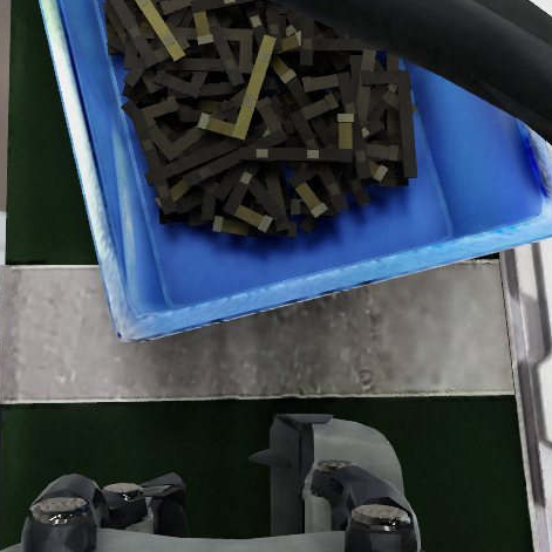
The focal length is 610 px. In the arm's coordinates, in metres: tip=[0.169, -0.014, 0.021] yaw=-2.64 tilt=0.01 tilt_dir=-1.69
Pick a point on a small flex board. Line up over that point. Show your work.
Small flex board: pixel (209, 6)
Spot straight below the gripper: (227, 473)
Gap right in the image ≈ -0.008 m
Gap up in the image ≈ 0.169 m
Image right, in the arm's axes = (cos(yaw), sin(yaw)) = (cos(-2.64), sin(-2.64)) = (-0.877, -0.481)
Image up, in the arm's axes = (-sin(yaw), cos(yaw)) = (0.481, -0.877)
Move = gap right * image right + gap up * image up = -0.008 * (-0.877, -0.481) + 0.169 * (0.481, -0.877) = (0.088, -0.144) m
Goal = tip + move = (0.169, -0.014) + (0.088, -0.144) = (0.257, -0.158) m
Length of the move = sqrt(0.088^2 + (-0.144)^2) = 0.169 m
Already lined up (within 0.02 m)? 0.169 >= 0.02, so no
